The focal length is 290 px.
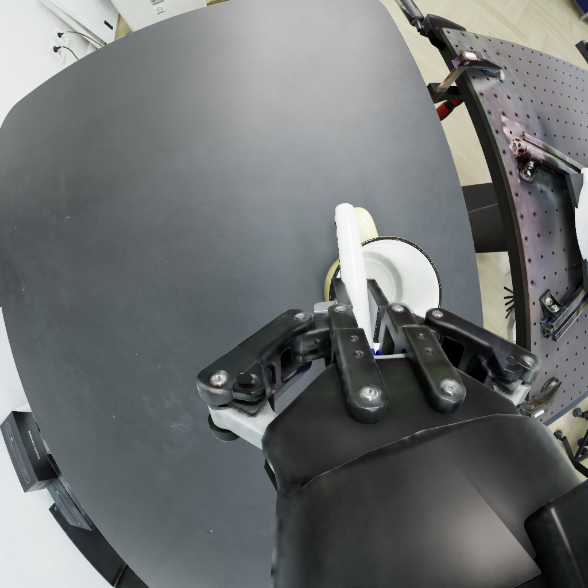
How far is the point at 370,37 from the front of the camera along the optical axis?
275mm

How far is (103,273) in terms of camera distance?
299 millimetres

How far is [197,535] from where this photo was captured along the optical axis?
337mm

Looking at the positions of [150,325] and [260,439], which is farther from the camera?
[150,325]

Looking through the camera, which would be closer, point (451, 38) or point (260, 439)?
point (260, 439)

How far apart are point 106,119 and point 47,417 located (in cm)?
45.4

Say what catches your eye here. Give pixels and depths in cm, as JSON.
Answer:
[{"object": "small black box", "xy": [30, 469], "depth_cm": 40.6}]

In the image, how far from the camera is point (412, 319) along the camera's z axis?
118 millimetres

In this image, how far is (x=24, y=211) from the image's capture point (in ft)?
0.944

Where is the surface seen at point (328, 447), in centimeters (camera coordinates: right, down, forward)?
(0.9, 3.9, 6.6)

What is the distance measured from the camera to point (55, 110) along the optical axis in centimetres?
27.4

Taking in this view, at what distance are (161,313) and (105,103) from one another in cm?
30.3

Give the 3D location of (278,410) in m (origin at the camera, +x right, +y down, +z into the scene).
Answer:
(-0.018, 0.134, 0.316)

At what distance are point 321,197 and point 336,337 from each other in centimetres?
22.9

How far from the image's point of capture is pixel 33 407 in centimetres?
31.5

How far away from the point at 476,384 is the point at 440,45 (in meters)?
0.481

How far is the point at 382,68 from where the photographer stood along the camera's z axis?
28.0 cm

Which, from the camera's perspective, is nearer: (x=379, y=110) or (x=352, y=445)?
(x=352, y=445)
